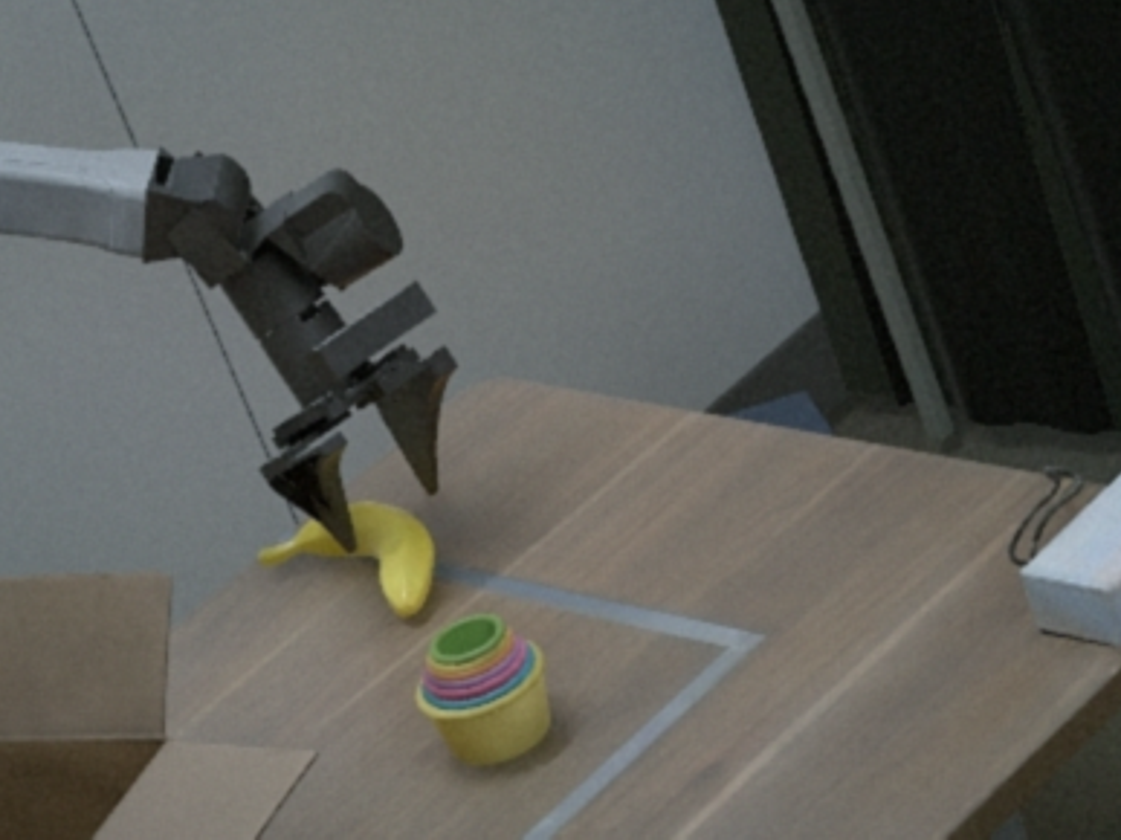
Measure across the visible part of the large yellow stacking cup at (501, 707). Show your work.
True size ≈ 7.2 cm
Edge pixels: (440, 733), (545, 689)
Size in the image = √((545 − 440)² + (733 − 689)²) = 114 px
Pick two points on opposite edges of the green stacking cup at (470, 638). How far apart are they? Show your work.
True size ≈ 5.1 cm
Edge pixels: (431, 658), (503, 622)
Size in the image = √((503 − 431)² + (658 − 622)²) = 80 px
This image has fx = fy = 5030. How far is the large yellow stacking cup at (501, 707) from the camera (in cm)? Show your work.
Depth = focal length × true size ÷ size in the image = 5030 × 7.2 ÷ 114 = 317.7 cm
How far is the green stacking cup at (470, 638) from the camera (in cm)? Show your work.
Depth = focal length × true size ÷ size in the image = 5030 × 5.1 ÷ 80 = 320.7 cm
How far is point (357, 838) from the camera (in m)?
3.176
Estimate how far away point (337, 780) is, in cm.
324.5
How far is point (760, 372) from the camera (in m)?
5.237
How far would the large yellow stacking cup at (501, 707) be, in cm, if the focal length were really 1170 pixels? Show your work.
Depth = focal length × true size ÷ size in the image = 1170 × 7.2 ÷ 114 = 73.9 cm
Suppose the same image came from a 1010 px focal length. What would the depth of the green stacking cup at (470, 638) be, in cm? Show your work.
Depth = focal length × true size ÷ size in the image = 1010 × 5.1 ÷ 80 = 64.4 cm
